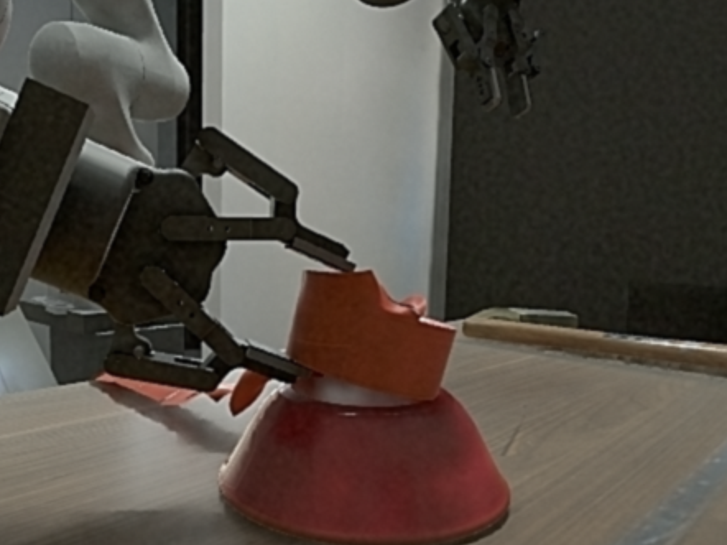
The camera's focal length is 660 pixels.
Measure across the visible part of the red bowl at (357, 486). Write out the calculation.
Physical span ≈ 14.6 cm
Edge pixels: (233, 450), (504, 478)
Apparent span = √((504 − 233)² + (478 − 450)²) = 272 px
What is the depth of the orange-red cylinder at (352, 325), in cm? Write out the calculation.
Physical span ≈ 8.5 cm
Edge pixels: (294, 312), (452, 348)
Apparent span = √((452 − 294)² + (348 − 312)²) = 162 px
Depth = focal length × physical span / apparent span = 660 × 8.5 / 162 = 34.6 cm
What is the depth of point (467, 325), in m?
0.889
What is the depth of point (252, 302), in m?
1.797
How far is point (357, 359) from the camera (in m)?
0.331
